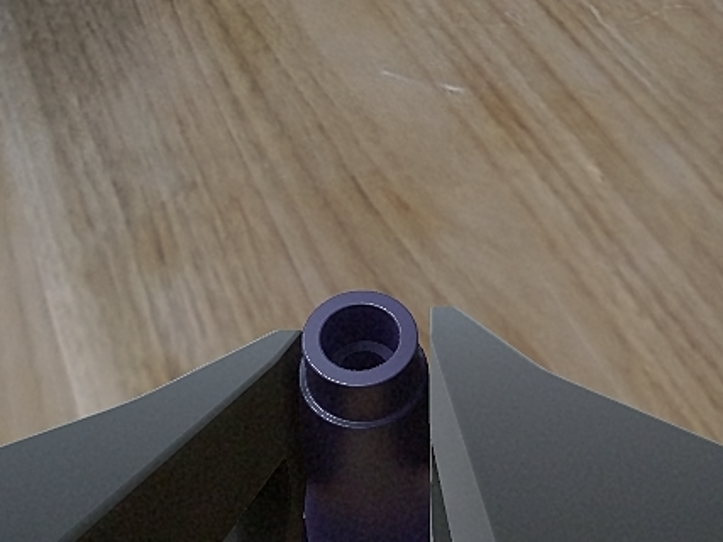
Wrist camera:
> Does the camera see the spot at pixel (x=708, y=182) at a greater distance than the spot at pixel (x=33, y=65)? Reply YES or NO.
NO
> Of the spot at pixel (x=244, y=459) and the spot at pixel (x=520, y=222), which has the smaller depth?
The spot at pixel (x=244, y=459), it seems.
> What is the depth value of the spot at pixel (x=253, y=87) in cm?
Around 27.7 cm.
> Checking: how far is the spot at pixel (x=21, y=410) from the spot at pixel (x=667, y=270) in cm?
They're about 14.9 cm apart.
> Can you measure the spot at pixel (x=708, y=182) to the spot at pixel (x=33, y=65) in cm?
About 18.8 cm apart.
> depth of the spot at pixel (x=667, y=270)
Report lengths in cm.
About 22.9 cm from the camera.
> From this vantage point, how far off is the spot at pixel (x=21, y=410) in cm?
Depth: 21.6 cm.
